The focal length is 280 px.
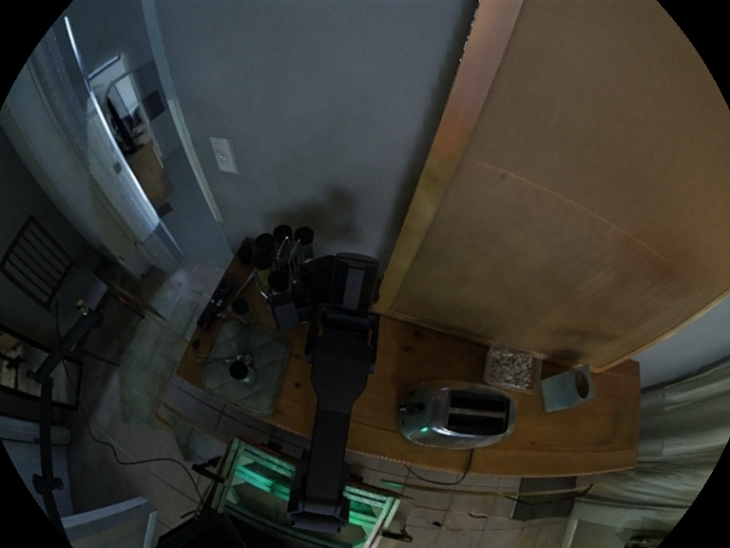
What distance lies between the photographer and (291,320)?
0.431 metres

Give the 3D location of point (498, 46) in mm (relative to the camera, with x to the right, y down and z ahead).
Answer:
(149, -255, 208)

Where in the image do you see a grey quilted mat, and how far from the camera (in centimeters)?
[263,391], 62.1 centimeters

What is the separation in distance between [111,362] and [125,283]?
0.630 metres

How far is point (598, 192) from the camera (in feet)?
0.981

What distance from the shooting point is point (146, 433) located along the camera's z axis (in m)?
1.115

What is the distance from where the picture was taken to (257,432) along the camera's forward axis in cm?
127.9

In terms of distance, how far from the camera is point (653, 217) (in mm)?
274

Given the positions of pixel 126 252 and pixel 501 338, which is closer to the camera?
pixel 501 338

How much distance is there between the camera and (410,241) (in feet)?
1.673

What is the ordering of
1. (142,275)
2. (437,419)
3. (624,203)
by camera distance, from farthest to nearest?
(142,275)
(437,419)
(624,203)

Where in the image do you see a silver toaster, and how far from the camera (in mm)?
[428, 404], 504 mm

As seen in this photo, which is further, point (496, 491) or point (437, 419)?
point (496, 491)

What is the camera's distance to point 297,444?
128.3 centimetres

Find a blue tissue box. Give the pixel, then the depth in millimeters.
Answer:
[556, 391], 635 millimeters

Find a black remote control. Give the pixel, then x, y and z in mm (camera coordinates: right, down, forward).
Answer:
(218, 296), at (-419, 64, 708)

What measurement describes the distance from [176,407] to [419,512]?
1.556m

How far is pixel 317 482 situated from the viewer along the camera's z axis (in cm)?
24.3

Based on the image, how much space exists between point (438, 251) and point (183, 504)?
1892 mm

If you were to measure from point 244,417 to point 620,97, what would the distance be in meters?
1.817

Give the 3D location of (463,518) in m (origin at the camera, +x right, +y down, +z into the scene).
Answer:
(0.597, 1.480, 1.132)
